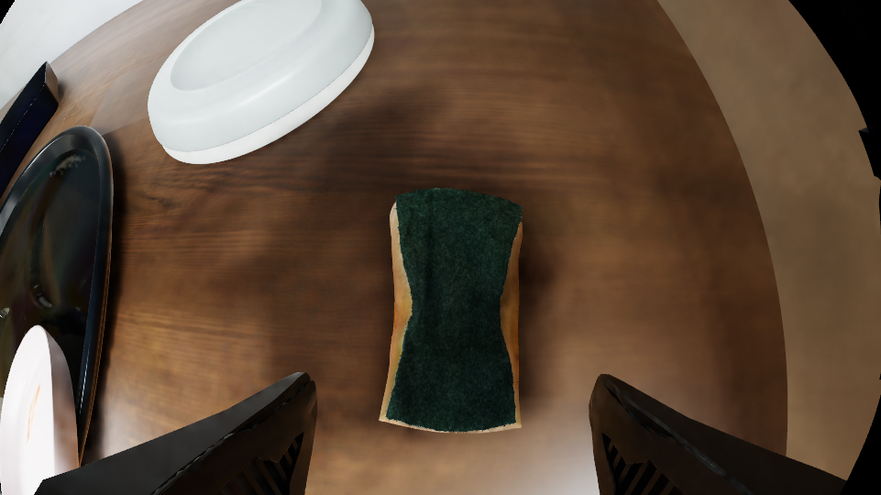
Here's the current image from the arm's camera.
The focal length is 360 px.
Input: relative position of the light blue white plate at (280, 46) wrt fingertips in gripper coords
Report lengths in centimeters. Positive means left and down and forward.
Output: (10.7, -12.9, 13.5)
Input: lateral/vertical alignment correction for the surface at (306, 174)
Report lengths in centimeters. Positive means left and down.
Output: (8.1, -4.8)
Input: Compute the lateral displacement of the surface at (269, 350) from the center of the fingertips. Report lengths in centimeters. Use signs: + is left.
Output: 8.7
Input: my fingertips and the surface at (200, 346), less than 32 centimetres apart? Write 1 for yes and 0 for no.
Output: 1
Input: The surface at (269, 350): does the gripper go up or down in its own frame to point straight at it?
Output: down
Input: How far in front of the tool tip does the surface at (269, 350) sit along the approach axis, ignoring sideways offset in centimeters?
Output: 4.6
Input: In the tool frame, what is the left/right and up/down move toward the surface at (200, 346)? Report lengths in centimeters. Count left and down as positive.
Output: (13.1, 2.4)
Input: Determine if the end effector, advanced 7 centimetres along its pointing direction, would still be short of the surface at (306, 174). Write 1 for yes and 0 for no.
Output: 1
